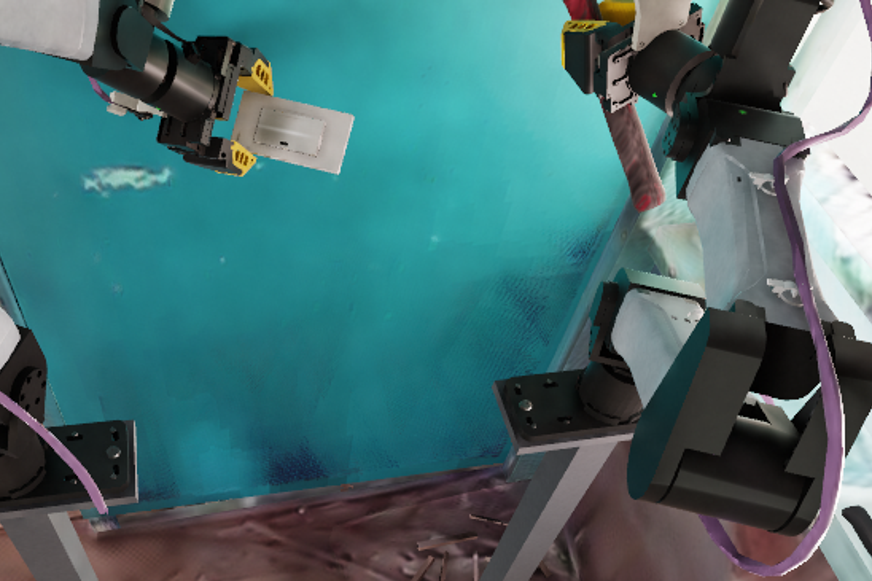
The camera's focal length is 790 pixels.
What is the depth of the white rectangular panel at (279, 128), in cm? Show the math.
Physical size ≈ 11.7 cm
Edge pixels: (235, 118), (346, 145)
Apparent size = √((346 - 235)² + (145 - 118)²) = 114 px
Depth = focal length × physical size / apparent size = 790 × 11.7 / 114 = 81.1 cm
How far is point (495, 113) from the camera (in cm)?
100.9
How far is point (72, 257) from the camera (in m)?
1.044
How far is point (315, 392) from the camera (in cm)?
143.1
